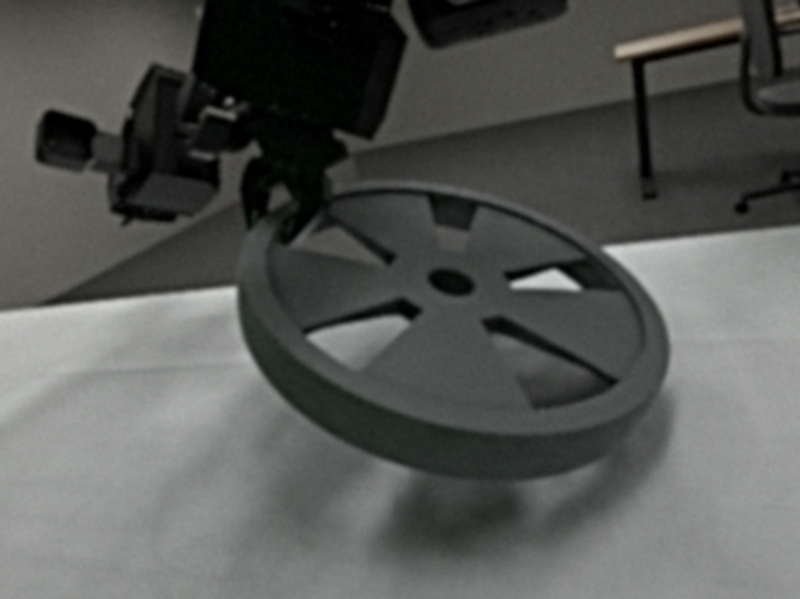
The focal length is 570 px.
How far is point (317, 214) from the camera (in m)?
0.41
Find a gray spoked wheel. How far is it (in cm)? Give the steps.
Location: (447, 354)
Edges: (237, 279), (661, 385)
Apparent span = √((661 - 237)² + (385 - 279)²) = 437 px
Actual span ≈ 25.4 cm
Depth = focal length × actual span / apparent span = 570 × 25.4 / 437 = 33.1 cm
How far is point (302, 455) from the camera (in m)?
0.41
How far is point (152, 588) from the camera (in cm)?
33.0
